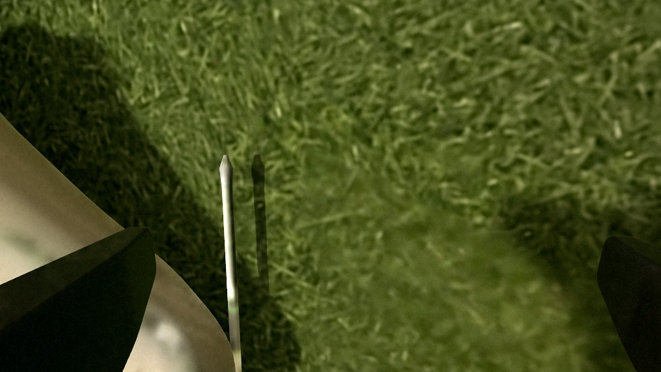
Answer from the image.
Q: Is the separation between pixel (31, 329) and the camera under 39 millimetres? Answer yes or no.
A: no
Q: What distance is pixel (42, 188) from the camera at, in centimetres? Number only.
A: 18.7
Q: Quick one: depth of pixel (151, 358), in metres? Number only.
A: 0.186
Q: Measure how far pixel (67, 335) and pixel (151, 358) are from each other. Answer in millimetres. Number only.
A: 114
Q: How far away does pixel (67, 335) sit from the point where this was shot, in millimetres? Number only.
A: 80
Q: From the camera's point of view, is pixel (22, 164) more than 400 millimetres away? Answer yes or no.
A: no
